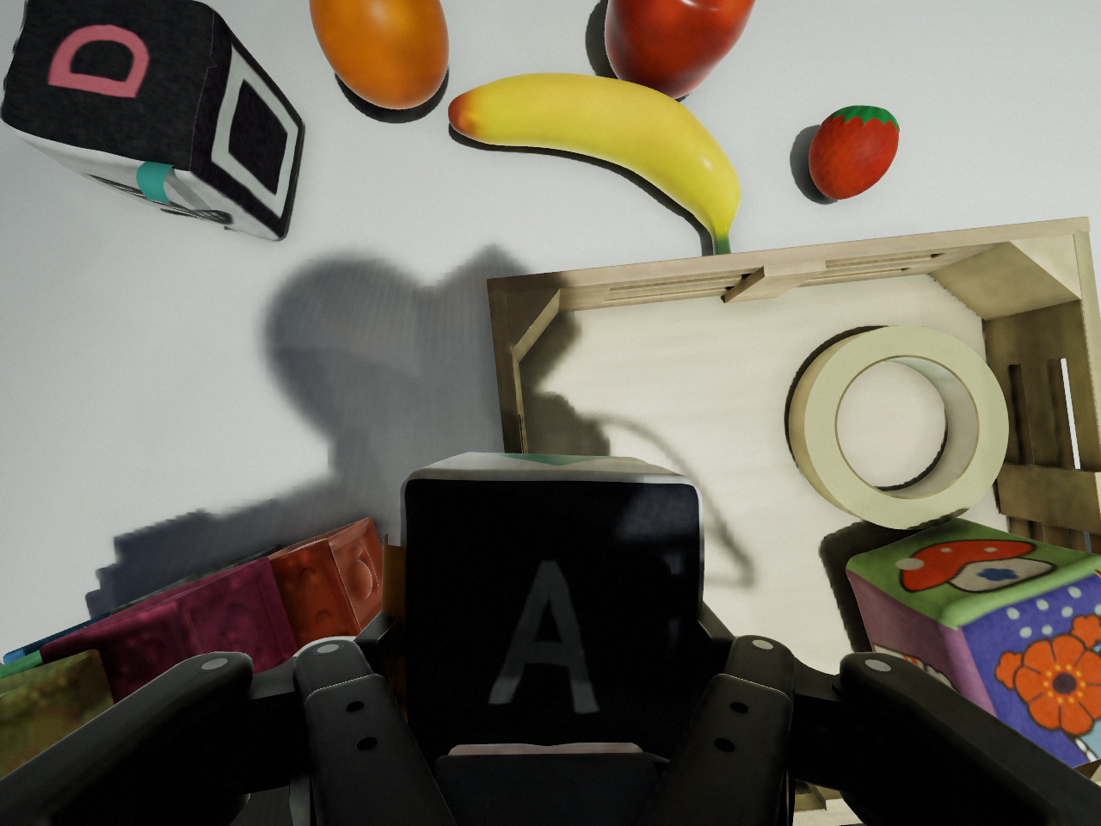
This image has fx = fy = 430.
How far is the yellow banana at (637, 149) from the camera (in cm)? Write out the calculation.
Real size ≈ 14.6 cm
Endpoints: (493, 80), (740, 199)
Size in pixels = √((740 - 493)² + (199 - 80)²) = 274 px
Distance from the camera = focal length · real size / size in pixels = 430 · 14.6 / 274 = 22.9 cm
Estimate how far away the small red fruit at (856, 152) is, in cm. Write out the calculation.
Real size ≈ 4.5 cm
Endpoints: (824, 120), (881, 178)
Size in pixels = √((881 - 824)² + (178 - 120)²) = 81 px
Distance from the camera = focal length · real size / size in pixels = 430 · 4.5 / 81 = 23.9 cm
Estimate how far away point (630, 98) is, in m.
0.225
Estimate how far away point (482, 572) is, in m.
0.108
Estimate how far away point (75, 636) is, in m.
0.156
